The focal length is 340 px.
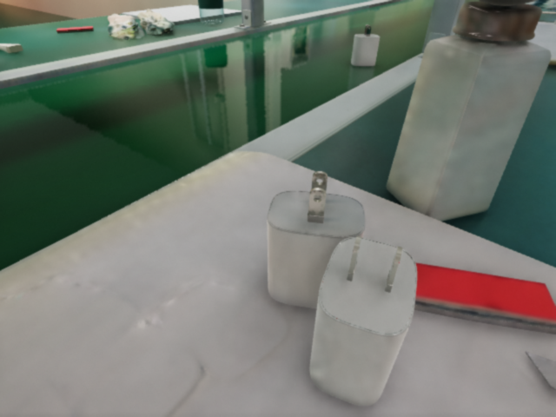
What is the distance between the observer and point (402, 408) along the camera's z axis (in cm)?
12.6

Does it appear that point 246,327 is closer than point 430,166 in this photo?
Yes

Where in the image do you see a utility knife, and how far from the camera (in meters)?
[548, 370], 0.135 meters

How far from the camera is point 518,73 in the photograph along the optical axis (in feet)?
0.592

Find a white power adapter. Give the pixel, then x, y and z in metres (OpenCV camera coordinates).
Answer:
[302, 232], at (0.010, 0.009, 0.135)

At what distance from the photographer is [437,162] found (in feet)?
0.679

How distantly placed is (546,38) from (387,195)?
2.162 ft

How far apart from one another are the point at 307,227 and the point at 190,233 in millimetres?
93

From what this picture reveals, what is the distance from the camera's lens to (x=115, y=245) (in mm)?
195

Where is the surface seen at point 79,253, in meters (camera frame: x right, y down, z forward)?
(-0.111, 0.025, 0.191)

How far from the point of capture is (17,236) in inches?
9.28

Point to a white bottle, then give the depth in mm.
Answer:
[436, 142], 205 mm

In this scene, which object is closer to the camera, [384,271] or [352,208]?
[384,271]

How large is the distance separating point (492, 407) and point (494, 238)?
0.124 metres

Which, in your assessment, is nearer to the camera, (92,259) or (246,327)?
(246,327)

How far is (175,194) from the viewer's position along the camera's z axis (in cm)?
24.3

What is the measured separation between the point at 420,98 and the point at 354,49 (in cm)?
42.9

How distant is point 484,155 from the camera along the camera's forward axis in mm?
208

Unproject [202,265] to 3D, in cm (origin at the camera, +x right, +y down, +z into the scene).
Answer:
(-4.0, 3.1, 18.3)

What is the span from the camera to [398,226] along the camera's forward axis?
21.0 cm

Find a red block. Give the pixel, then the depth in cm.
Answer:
(523, 307), 15.5 cm
